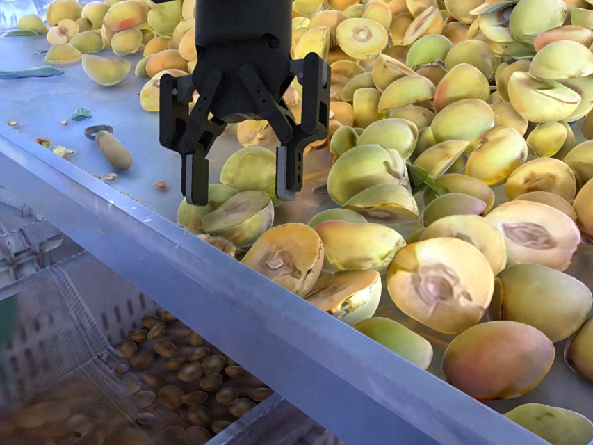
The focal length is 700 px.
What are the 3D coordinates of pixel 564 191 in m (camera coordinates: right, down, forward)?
(0.211, -0.024, 0.552)

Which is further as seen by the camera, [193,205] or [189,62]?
[189,62]

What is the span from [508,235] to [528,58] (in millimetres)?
273

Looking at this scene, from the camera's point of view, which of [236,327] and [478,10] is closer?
[236,327]

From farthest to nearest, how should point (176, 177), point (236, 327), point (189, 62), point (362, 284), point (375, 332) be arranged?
1. point (189, 62)
2. point (176, 177)
3. point (236, 327)
4. point (362, 284)
5. point (375, 332)

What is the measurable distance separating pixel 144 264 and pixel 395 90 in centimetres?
30.8

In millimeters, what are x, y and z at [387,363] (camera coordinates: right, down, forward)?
(43, 67, 332)

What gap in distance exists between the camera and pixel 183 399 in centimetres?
74.4

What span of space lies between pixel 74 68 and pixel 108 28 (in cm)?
11.4

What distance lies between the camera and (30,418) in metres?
0.747

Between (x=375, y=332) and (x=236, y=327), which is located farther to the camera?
(x=236, y=327)

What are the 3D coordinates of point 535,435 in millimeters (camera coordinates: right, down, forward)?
(98, 87, 288)

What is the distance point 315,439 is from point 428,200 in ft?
0.792

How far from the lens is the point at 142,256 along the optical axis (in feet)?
1.738

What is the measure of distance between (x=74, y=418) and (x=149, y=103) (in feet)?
1.219

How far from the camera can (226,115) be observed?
53.3cm

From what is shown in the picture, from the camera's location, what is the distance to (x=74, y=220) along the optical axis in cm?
61.6

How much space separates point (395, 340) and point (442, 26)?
542 mm

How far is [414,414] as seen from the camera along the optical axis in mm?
317

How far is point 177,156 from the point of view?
0.723m

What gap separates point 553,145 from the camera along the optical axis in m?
0.595

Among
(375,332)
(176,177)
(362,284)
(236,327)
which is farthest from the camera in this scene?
(176,177)

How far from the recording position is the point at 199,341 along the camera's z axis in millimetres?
835
